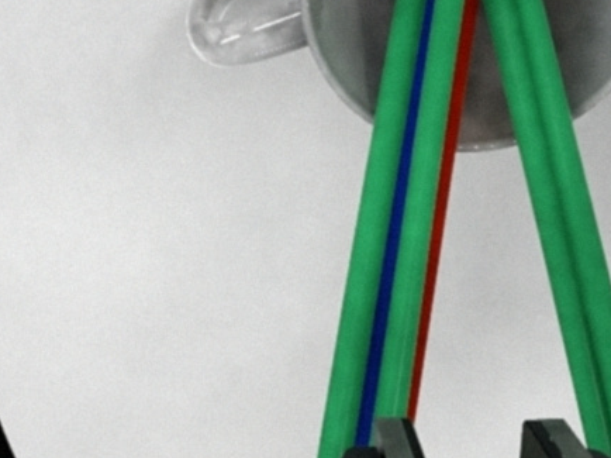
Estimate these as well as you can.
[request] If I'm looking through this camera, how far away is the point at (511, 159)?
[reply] 14.7 in
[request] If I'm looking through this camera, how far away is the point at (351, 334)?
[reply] 8.9 in
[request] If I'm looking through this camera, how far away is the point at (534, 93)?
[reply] 9.8 in
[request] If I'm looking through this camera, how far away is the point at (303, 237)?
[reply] 15.7 in
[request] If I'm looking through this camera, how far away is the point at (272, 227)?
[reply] 15.5 in
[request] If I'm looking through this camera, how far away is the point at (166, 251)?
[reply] 15.9 in
